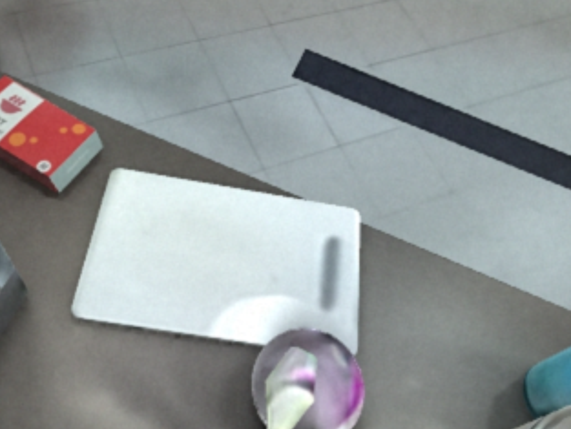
### whether the white cutting board near 192,285 is farther from the viewer than point 477,170
Write 1 for yes and 0 for no.
0

### Where along the depth axis is the red food box near 31,145, counting from the camera? Use m.
Approximately 0.83 m.

### What's the depth of point 502,108 in this frame? Use m.
Approximately 2.22 m.

